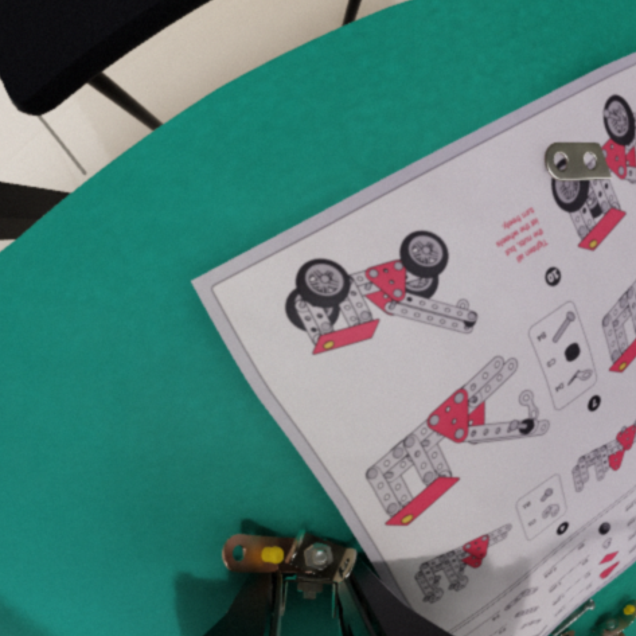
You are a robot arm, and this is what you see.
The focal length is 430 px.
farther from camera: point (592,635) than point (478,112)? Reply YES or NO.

YES

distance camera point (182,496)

around 100 millimeters

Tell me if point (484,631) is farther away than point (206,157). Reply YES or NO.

YES

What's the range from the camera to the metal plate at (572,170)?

around 88 millimeters

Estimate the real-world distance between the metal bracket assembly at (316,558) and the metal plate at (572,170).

around 112 millimeters

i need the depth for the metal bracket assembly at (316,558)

around 95 millimeters

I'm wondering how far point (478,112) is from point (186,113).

around 66 millimeters

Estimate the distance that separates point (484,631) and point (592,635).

around 79 millimeters

